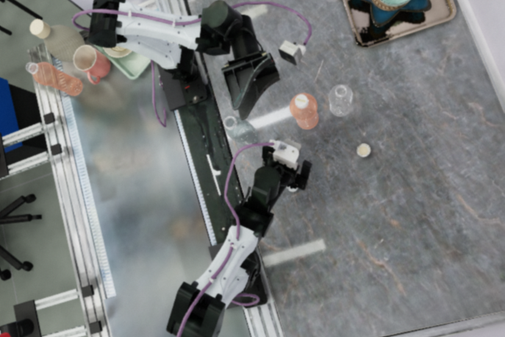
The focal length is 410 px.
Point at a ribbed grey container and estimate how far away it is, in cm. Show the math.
Position in the image: (70, 41)
Edges: (47, 49), (63, 25)
Apparent span = √((63 - 47)² + (49 - 25)²) = 29 px
Actual span ≈ 9.0 cm
Depth = focal length × actual span / apparent span = 410 × 9.0 / 29 = 127.2 cm
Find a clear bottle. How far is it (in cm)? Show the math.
Position in the image: (236, 129)
Edges: (232, 139), (249, 122)
Apparent span = √((249 - 232)² + (139 - 122)²) = 24 px
Actual span ≈ 6.5 cm
Depth = focal length × actual span / apparent span = 410 × 6.5 / 24 = 111.0 cm
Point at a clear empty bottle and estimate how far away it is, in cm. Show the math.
Position in the image: (339, 99)
Edges: (329, 100), (351, 100)
Apparent span = 351 - 329 = 22 px
Actual span ≈ 5.3 cm
Depth = focal length × actual span / apparent span = 410 × 5.3 / 22 = 98.8 cm
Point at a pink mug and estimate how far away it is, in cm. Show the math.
Position in the image: (87, 59)
Edges: (83, 71), (101, 53)
Apparent span = √((101 - 83)² + (71 - 53)²) = 25 px
Actual span ≈ 8.3 cm
Depth = focal length × actual span / apparent span = 410 × 8.3 / 25 = 136.1 cm
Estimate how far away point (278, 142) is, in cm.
90.5
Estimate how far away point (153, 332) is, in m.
1.227
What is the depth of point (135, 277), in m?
1.260
